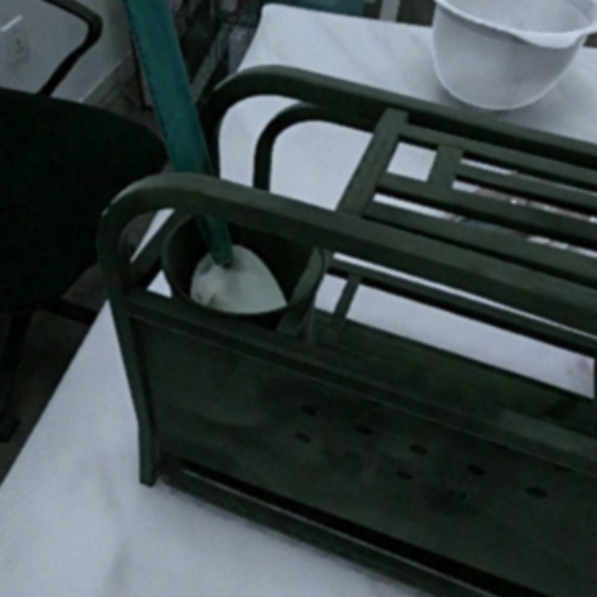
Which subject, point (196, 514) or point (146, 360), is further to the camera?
point (196, 514)

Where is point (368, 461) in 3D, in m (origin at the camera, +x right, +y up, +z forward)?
(0.035, -0.082, 0.286)

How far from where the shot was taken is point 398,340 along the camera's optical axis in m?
0.46

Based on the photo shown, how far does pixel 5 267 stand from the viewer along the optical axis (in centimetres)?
85.1

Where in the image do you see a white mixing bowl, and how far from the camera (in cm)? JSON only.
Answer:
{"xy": [544, 24], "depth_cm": 76.9}

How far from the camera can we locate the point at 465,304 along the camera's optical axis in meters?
0.41

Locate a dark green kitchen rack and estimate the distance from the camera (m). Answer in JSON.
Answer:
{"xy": [395, 463], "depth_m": 0.278}

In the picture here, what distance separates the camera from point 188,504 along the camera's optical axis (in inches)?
14.92

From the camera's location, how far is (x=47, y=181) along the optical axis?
39.00 inches

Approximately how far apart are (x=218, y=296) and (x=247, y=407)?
0.192 feet

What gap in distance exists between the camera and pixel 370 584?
1.167ft

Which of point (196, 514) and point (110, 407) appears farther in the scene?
point (110, 407)

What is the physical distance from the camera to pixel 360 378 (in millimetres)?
224

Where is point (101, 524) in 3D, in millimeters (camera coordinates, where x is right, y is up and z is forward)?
(-127, -146, 365)

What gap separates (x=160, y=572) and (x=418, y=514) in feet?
0.54

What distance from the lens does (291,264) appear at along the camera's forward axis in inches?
11.72

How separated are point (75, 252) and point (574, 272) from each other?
0.84 metres

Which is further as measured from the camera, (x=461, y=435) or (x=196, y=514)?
(x=196, y=514)

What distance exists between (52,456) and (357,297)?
11.01 inches

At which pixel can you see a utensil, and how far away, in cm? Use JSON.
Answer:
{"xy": [148, 12], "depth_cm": 24.1}
